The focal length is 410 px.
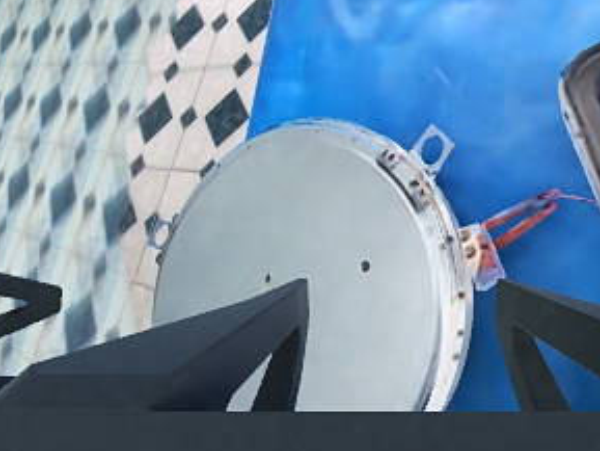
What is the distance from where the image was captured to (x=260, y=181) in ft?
0.791

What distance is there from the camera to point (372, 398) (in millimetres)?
184

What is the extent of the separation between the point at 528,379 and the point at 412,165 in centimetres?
11.8

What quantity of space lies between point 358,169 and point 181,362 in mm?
162

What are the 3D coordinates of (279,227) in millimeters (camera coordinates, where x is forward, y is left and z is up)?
(228, 8, 1)

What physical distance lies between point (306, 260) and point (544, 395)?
135mm

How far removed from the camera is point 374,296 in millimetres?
189

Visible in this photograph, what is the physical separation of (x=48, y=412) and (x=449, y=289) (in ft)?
0.498

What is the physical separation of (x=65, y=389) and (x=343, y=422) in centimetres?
2.9

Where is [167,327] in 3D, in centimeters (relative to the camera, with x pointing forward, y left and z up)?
(7.1, 1.9, -1.5)

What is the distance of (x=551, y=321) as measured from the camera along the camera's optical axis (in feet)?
0.262

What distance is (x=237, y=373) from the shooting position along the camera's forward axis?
0.070 m

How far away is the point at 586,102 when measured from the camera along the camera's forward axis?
134mm

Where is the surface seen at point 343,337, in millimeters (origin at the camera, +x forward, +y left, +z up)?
(196, -23, -50)

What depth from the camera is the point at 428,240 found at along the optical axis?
0.177 metres

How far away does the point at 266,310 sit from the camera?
82mm

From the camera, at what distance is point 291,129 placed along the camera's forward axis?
0.767ft

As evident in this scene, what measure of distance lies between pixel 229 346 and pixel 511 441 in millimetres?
40
